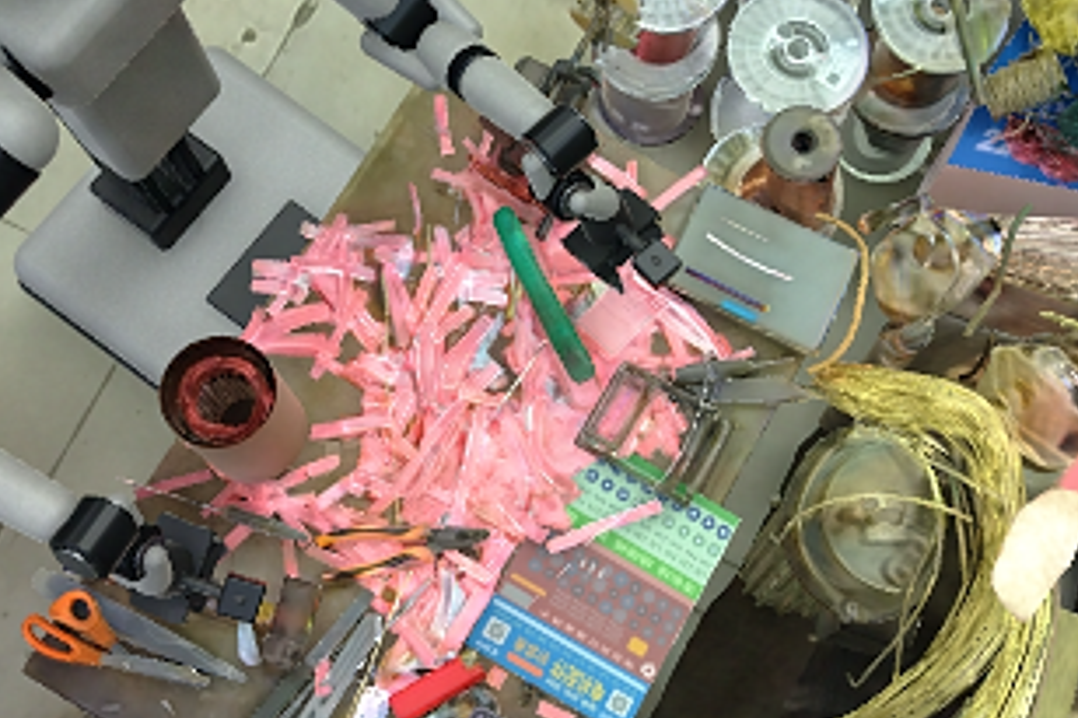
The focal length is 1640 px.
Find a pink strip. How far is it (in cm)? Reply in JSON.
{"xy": [344, 285], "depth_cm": 199.6}
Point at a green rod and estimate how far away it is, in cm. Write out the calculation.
Pixel: (554, 323)
Opposite edges: (497, 210), (587, 381)
Size in the image = √((587 - 497)² + (381 - 210)²) = 193 px
Real size ≈ 24.0 cm
Distance from the camera = focal length · real size / size in the image = 1640 · 24.0 / 193 = 203.9 cm
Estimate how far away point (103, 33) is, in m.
1.640
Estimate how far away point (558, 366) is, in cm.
198.7
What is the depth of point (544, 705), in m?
1.882
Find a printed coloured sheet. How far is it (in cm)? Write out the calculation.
Pixel: (575, 635)
Opposite edges: (544, 689), (652, 490)
Size in the image = √((652 - 544)² + (689 - 490)²) = 226 px
Real size ≈ 26.2 cm
Distance from the camera = focal length · real size / size in the image = 1640 · 26.2 / 226 = 190.1 cm
